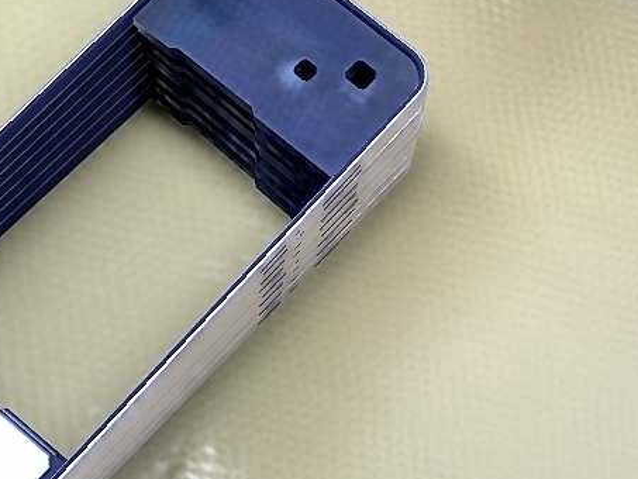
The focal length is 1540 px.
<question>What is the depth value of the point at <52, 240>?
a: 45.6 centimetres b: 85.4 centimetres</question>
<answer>a</answer>
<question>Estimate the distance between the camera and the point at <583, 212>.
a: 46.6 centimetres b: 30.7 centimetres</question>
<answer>a</answer>
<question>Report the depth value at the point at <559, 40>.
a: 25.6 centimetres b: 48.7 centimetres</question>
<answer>b</answer>
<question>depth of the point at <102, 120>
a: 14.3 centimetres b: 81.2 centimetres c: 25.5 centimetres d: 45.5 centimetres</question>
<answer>d</answer>
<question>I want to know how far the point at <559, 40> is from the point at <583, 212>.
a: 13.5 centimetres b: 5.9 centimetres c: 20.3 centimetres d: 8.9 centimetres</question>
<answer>b</answer>
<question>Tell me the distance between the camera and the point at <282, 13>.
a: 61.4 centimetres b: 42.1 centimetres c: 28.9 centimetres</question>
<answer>b</answer>
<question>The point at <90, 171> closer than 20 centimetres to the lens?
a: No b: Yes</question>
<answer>a</answer>
